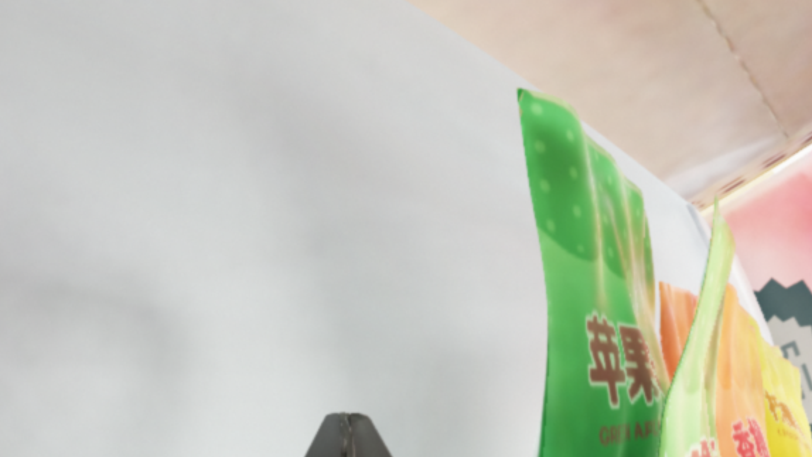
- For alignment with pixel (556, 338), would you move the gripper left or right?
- right
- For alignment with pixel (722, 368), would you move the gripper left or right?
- right
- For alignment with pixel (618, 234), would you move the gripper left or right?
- right
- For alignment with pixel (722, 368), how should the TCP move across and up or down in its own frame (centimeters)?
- 13.8 centimeters to the right, 5.6 centimeters down
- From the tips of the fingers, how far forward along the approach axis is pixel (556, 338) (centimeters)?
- 2.5 centimeters
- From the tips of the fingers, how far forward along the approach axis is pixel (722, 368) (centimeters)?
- 7.9 centimeters
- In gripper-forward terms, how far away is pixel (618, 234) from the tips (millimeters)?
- 72 millimeters
